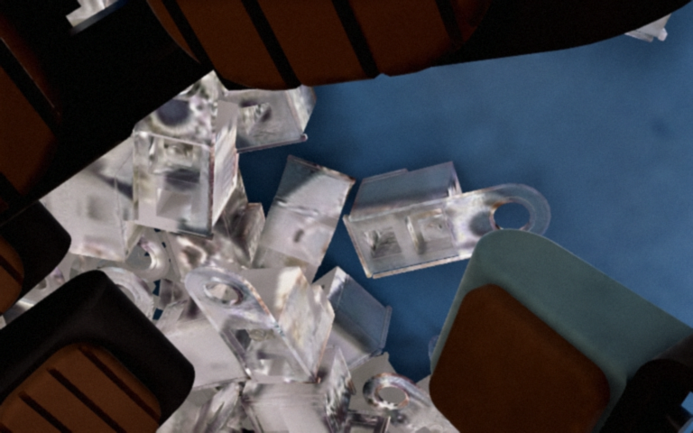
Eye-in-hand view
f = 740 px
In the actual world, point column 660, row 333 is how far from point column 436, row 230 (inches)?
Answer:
roughly 4 inches
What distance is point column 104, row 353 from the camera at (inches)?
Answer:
That's 3 inches.
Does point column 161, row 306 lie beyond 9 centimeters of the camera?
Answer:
yes
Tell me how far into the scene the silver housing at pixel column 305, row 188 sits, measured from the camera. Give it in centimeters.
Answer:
It's 18 centimeters away.
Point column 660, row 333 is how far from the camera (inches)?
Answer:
3 inches from the camera.
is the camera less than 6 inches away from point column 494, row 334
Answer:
yes
